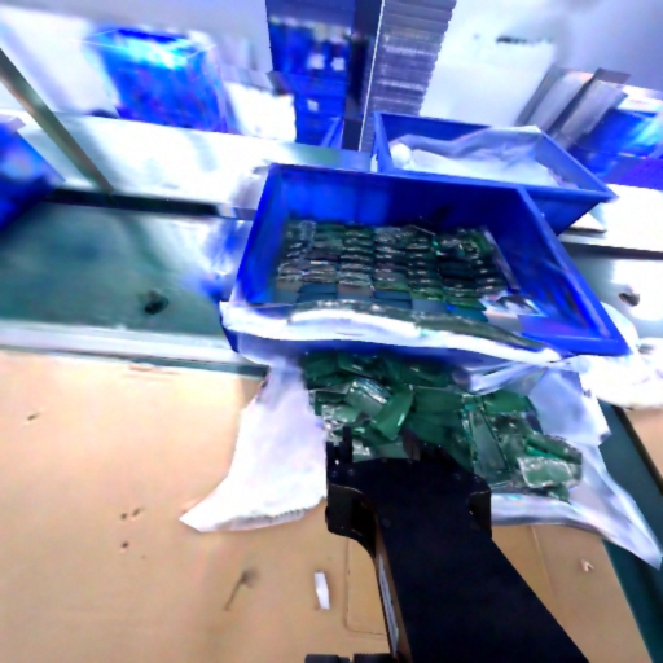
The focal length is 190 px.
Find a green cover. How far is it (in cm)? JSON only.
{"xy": [479, 422], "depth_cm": 29.1}
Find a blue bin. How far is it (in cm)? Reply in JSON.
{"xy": [580, 201], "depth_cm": 52.7}
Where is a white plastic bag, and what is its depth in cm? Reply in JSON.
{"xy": [290, 435], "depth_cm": 29.1}
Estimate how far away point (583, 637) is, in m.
0.224
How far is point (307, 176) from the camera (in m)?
0.426
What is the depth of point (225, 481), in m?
0.259
